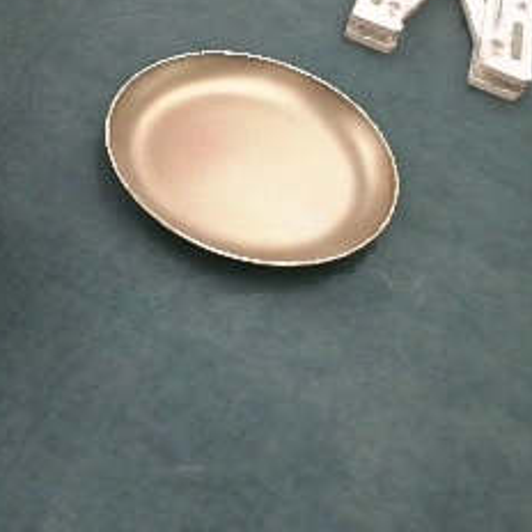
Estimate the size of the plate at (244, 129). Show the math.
Physical span ~ 13.9 cm
Opposite edges: (108, 111), (394, 206)
Apparent span = sqrt((394 - 108)**2 + (206 - 111)**2) = 301 px
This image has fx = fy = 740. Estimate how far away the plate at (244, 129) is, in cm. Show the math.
Distance from the camera = focal length * physical span / apparent span = 740 * 13.9 / 301 = 34.2 cm
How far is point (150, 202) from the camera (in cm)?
31.9
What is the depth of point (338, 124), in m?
0.382
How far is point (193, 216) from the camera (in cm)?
32.3
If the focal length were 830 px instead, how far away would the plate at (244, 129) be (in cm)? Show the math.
Distance from the camera = focal length * physical span / apparent span = 830 * 13.9 / 301 = 38.3 cm
